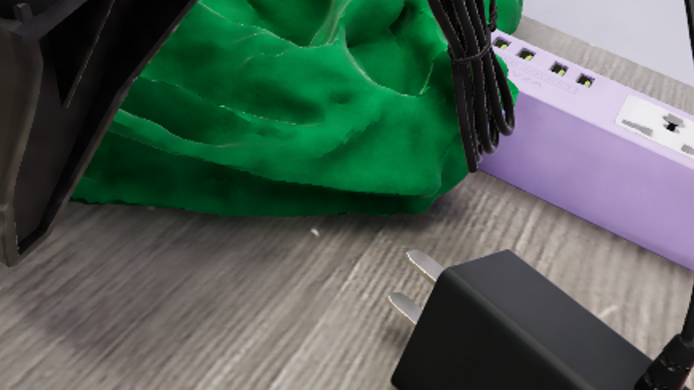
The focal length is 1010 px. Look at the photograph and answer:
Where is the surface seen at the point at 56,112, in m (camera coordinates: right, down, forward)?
(-0.053, -0.015, 0.181)

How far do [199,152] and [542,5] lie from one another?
0.392 metres

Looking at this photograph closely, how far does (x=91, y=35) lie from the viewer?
0.159 meters

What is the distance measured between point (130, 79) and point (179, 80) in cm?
10.5

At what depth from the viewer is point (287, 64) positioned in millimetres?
274

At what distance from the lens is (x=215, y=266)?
0.808 ft

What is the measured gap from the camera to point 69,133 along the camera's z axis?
7.47 inches

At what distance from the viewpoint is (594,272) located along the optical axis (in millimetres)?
306

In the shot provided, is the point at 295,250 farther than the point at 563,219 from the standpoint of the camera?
No

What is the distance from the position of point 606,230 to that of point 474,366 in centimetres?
13.8

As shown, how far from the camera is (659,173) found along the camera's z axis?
318 millimetres

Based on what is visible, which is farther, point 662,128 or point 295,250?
point 662,128

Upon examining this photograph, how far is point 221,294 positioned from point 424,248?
7.2cm

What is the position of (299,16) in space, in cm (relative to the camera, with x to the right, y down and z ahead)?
(-1.5, -5.7, 32.5)

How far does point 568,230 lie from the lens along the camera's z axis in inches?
12.76

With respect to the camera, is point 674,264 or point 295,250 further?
point 674,264

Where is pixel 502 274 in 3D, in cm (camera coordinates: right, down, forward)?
(3.3, 1.7, 21.7)

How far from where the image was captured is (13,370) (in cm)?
19.4

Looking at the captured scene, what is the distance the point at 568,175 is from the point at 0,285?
18.7 cm

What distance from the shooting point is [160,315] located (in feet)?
0.733

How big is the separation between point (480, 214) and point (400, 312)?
0.286ft
